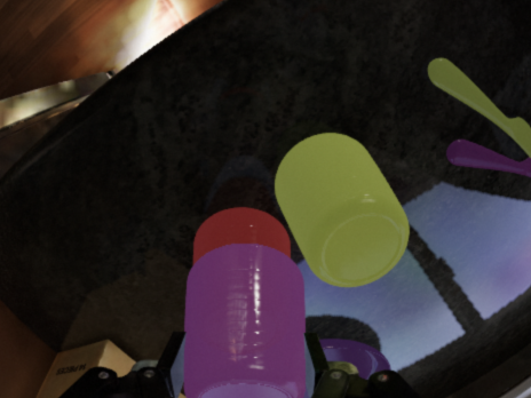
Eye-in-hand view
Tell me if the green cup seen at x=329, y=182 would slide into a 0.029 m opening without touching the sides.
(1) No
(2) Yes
1
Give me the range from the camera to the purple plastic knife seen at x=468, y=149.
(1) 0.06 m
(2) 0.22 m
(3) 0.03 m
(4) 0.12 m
2
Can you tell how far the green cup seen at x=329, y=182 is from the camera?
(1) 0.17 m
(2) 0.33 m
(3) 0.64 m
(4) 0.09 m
1
